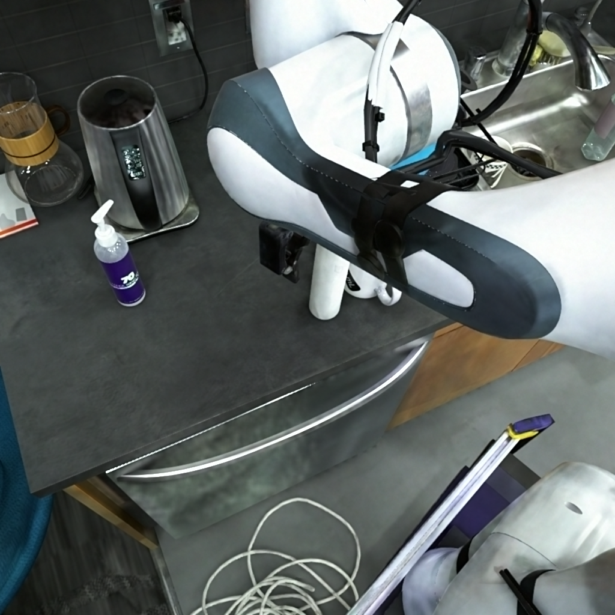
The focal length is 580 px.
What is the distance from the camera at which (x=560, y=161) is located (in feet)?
4.42

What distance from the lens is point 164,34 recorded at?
100.1 centimetres

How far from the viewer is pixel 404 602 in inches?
32.31

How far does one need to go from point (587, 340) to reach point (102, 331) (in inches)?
31.84

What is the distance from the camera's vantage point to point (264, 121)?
335 mm

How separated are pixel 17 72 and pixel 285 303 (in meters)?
0.56

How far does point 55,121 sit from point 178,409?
0.58 m

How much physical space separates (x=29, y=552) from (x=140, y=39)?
947 millimetres

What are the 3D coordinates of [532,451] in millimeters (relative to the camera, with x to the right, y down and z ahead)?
(682, 438, 1757)

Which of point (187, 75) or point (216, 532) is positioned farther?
point (216, 532)

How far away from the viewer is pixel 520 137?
1.38 m

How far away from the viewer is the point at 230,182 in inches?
14.70

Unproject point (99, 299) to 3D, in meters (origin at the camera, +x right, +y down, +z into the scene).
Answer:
(-0.346, -0.014, 0.965)

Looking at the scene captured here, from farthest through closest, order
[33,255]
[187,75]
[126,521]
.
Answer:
[126,521], [187,75], [33,255]

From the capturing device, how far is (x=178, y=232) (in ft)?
3.41

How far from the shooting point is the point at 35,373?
89.6cm

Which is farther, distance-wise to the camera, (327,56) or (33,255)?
(33,255)
